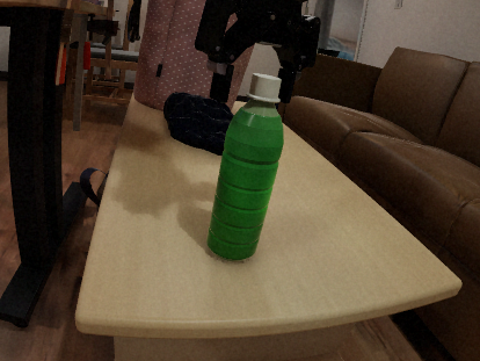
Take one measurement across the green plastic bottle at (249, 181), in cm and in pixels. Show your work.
Real span ≈ 6.0 cm
Edge pixels: (218, 175), (273, 186)
Span in the image = √((273 - 218)² + (186 - 175)²) = 56 px
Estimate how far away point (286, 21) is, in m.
0.32
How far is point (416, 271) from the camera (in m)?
0.38
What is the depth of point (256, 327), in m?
0.29
